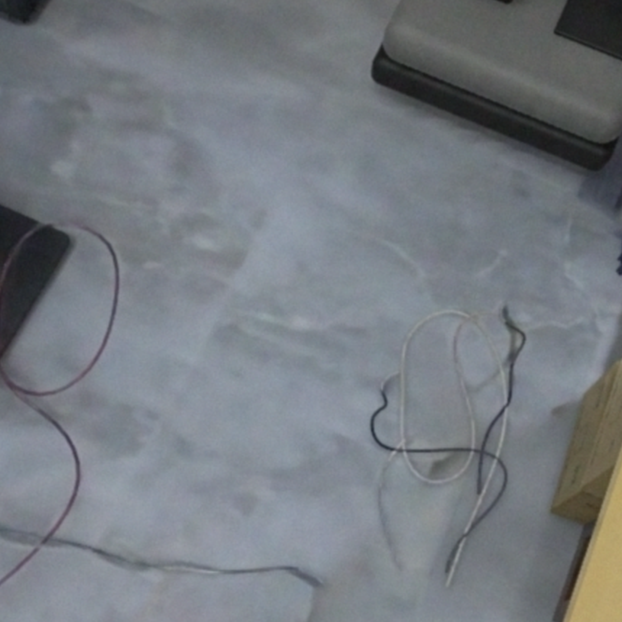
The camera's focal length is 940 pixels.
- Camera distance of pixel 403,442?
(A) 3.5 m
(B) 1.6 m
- B
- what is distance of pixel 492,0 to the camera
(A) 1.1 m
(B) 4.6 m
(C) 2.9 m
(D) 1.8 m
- D
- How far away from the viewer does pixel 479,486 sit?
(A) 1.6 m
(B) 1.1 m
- A
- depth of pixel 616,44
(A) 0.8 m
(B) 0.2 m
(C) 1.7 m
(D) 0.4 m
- C
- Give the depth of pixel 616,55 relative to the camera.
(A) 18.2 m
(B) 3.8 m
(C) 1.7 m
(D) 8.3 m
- C
